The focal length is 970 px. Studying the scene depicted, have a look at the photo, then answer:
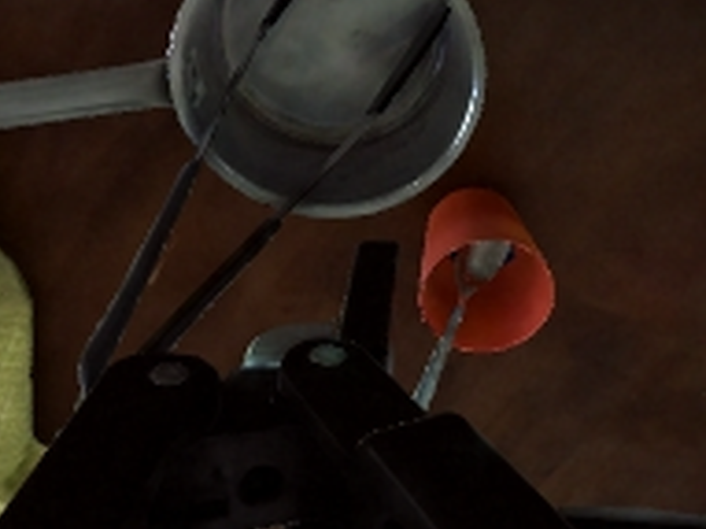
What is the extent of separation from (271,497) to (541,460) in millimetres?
630

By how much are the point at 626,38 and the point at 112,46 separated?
29.3 cm

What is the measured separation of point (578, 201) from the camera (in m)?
0.607

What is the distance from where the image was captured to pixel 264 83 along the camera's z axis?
1.834 feet

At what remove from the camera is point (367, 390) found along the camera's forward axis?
0.115 metres

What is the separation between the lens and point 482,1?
0.540 metres

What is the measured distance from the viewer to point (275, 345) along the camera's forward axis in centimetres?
13.5

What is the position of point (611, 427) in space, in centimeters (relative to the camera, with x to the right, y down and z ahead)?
(19.0, 11.9, 70.5)

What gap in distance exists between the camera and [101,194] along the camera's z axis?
1.987 ft

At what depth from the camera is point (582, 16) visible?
1.784 ft

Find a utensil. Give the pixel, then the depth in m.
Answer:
(478,264), 0.572 m

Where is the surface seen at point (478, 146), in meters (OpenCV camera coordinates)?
(0.077, -0.072, 0.587)

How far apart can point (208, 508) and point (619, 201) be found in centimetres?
52.6

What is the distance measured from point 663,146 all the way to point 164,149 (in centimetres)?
30.3

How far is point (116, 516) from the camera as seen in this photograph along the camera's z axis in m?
0.096
